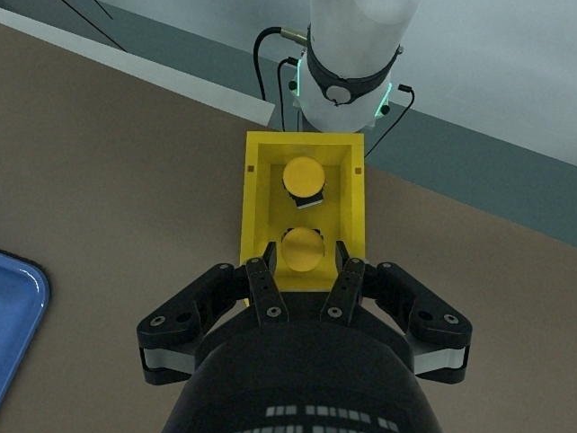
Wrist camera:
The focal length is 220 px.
### What is the depth value of the yellow button at [297, 248]?
around 199 mm

### Is it the case that pixel [349, 49] lies farther from the camera than pixel [537, 415]?
no

### distance camera pixel [224, 145]
around 285 mm

### What's the spatial distance between pixel [244, 223] and the yellow button at [297, 248]?
around 53 mm

